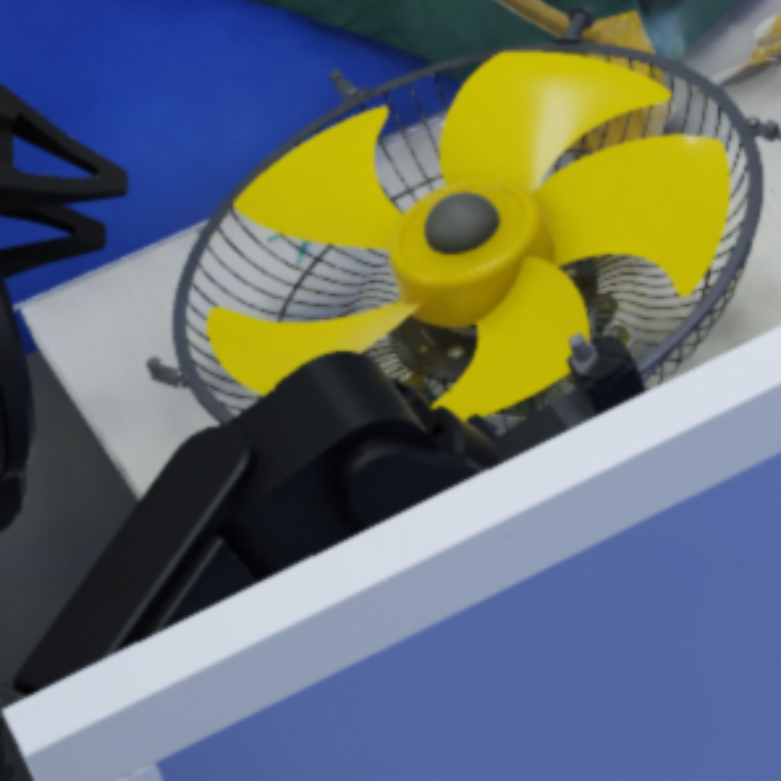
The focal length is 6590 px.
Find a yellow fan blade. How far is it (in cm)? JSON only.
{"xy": [315, 184], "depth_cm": 321.8}
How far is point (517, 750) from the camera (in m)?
2.493
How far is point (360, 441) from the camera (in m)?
2.868
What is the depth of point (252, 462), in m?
2.869
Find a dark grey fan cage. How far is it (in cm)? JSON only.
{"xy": [596, 313], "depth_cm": 320.2}
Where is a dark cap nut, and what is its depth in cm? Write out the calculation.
Position in the image: (457, 216)
Edge pixels: (424, 222), (500, 222)
Size in pixels = 500 - 424 = 76 px
Physical size ≈ 3.6 cm
Distance from the camera = focal length · physical size / size in pixels = 6590 · 3.6 / 76 = 312.2 cm
